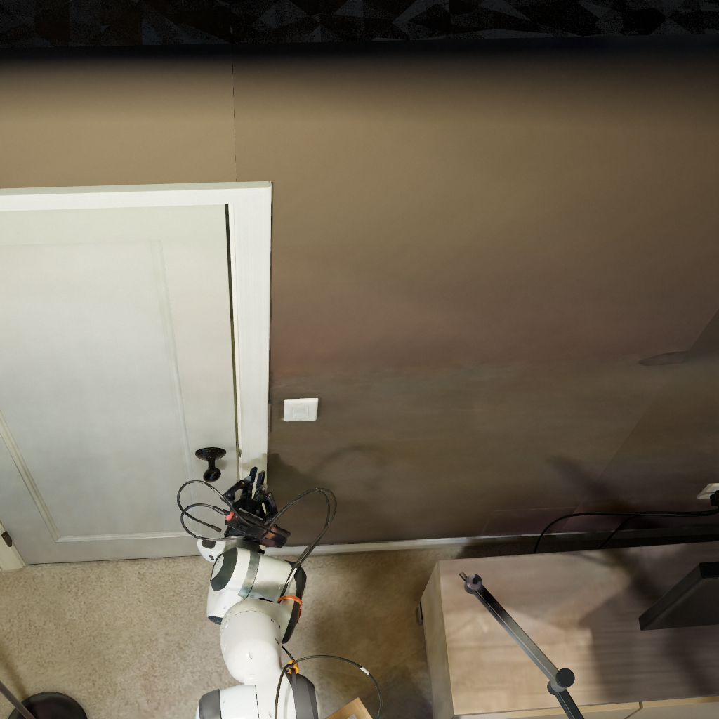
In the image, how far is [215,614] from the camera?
2819mm

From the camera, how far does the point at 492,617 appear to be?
3.52 m

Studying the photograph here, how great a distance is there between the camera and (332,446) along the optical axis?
10.465 ft

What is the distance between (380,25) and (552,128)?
0.922 feet

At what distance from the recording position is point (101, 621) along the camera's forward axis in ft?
12.80

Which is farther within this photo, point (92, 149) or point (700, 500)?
point (700, 500)

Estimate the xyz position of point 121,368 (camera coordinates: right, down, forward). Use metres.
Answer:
(-0.457, 0.017, 2.721)

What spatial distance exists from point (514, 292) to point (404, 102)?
2.182 ft

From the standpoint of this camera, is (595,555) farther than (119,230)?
Yes

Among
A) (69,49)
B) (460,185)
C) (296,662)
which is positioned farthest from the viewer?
(296,662)

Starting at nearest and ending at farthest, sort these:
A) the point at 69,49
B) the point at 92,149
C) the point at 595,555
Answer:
the point at 69,49 < the point at 92,149 < the point at 595,555

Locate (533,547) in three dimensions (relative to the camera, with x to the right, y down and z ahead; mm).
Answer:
(499, 537, 4061)

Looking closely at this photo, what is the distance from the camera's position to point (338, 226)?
221.8cm

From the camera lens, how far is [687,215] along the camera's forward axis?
2.27 metres

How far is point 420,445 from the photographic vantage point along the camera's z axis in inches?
127.10

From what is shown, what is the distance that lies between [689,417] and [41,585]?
6.071ft

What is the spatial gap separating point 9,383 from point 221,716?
786mm

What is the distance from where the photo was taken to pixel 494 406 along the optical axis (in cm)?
302.2

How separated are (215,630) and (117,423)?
1.10 m

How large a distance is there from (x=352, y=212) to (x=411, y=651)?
2034 mm

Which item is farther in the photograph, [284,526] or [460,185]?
[284,526]

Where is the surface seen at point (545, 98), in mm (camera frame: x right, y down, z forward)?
(251, -353, 1919)

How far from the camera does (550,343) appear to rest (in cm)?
272.2
